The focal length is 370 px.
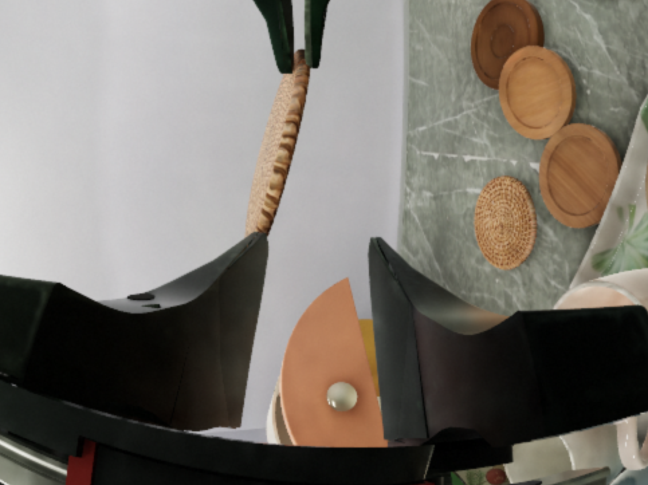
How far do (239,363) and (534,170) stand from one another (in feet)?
1.07

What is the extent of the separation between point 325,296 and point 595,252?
0.773ft

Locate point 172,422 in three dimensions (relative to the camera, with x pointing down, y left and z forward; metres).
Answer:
(0.036, 0.030, 0.063)

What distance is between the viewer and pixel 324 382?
28.0cm

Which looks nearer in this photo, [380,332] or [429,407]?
[429,407]

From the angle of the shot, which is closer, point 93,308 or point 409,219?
point 93,308

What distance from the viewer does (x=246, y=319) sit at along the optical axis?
4.91 inches

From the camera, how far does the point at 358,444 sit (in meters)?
0.25

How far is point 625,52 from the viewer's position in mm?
190

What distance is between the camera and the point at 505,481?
24.3 centimetres

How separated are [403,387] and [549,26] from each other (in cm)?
35.6

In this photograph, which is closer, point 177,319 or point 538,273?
point 177,319

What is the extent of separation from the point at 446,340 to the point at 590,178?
0.28 m

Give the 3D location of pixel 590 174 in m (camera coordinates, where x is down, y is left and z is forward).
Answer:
(-0.054, -0.221, 0.243)

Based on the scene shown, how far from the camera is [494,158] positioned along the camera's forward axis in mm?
373

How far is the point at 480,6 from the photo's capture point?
347 mm

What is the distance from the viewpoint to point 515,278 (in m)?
0.35
